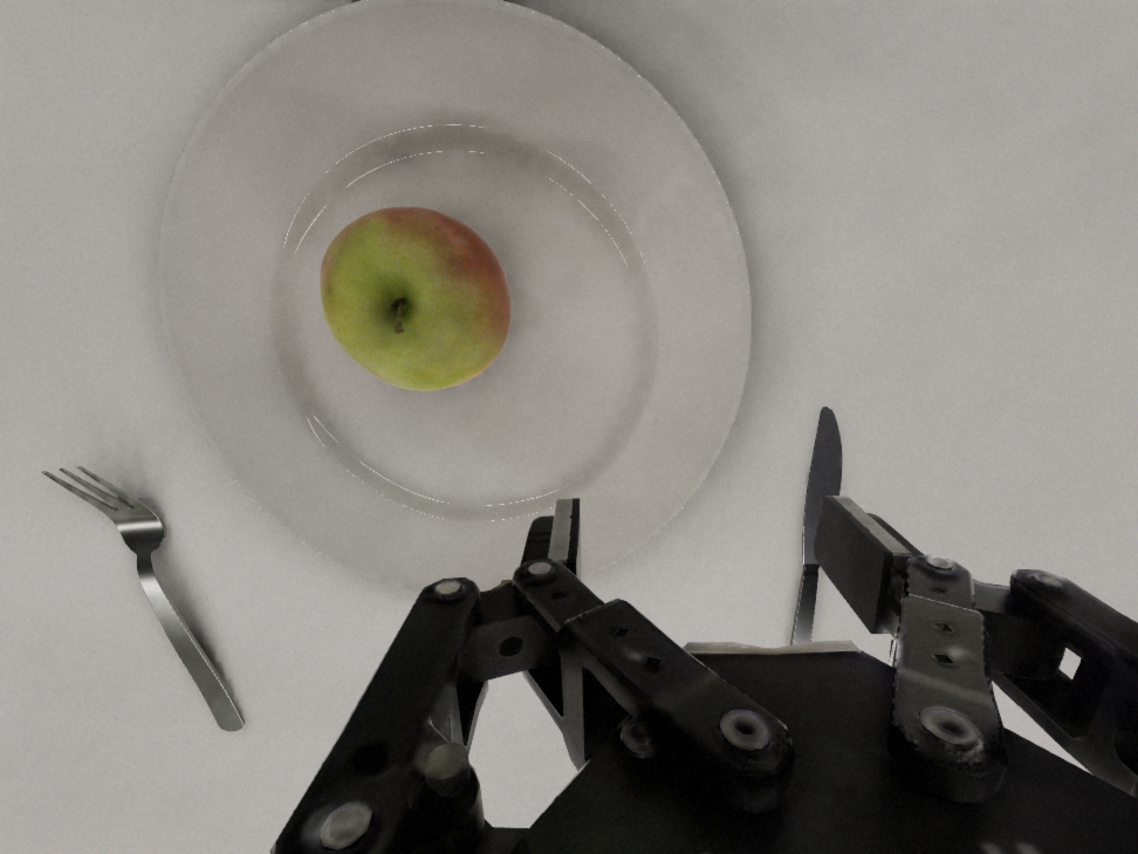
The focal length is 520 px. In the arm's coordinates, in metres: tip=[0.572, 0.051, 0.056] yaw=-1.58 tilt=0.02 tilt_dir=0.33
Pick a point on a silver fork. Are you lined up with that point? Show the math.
Silver fork: pixel (149, 533)
Where the gripper would land: (663, 438)
Error right in the image ≈ -0.278 m
Error up in the image ≈ -0.059 m
Image right, in the arm's axes = (cos(yaw), sin(yaw)) = (cos(-1.58), sin(-1.58)) = (-0.009, -1.000)
Image up, in the arm's axes = (-sin(yaw), cos(yaw)) = (1.000, -0.009)
Move = error right × image right + error up × image up = -0.278 × (-0.009, -1.000) + (-0.059) × (1.000, -0.009) = (-0.056, 0.279) m
Target = tip + move = (0.572, 0.051) + (-0.056, 0.279) = (0.516, 0.330) m
Distance to move = √((-0.056)² + 0.279²) = 0.285 m
Lined up (within 0.02 m)? 0.285 ≥ 0.02, so no
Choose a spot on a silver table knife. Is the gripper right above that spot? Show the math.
Silver table knife: pixel (822, 460)
Where the gripper would land: (663, 438)
Error right in the image ≈ 0.086 m
Error up in the image ≈ -0.019 m
Image right, in the arm's axes = (cos(yaw), sin(yaw)) = (cos(-1.58), sin(-1.58)) = (-0.009, -1.000)
Image up, in the arm's axes = (-sin(yaw), cos(yaw)) = (1.000, -0.009)
Move = error right × image right + error up × image up = 0.086 × (-0.009, -1.000) + (-0.019) × (1.000, -0.009) = (-0.020, -0.086) m
Target = tip + move = (0.572, 0.051) + (-0.020, -0.086) = (0.552, -0.035) m
Distance to move = √((-0.020)² + (-0.086)²) = 0.088 m
Lined up (within 0.02 m)? 0.088 ≥ 0.02, so no
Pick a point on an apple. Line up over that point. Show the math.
Apple: pixel (383, 265)
Where the gripper would land: (663, 438)
Error right in the image ≈ -0.102 m
Error up in the image ≈ 0.076 m
Image right, in the arm's axes = (cos(yaw), sin(yaw)) = (cos(-1.58), sin(-1.58)) = (-0.009, -1.000)
Image up, in the arm's axes = (-sin(yaw), cos(yaw)) = (1.000, -0.009)
Move = error right × image right + error up × image up = -0.102 × (-0.009, -1.000) + 0.076 × (1.000, -0.009) = (0.077, 0.101) m
Target = tip + move = (0.572, 0.051) + (0.077, 0.101) = (0.649, 0.152) m
Distance to move = √(0.077² + 0.101²) = 0.127 m
Lined up before moving (within 0.02 m)? 0.127 ≥ 0.02, so no
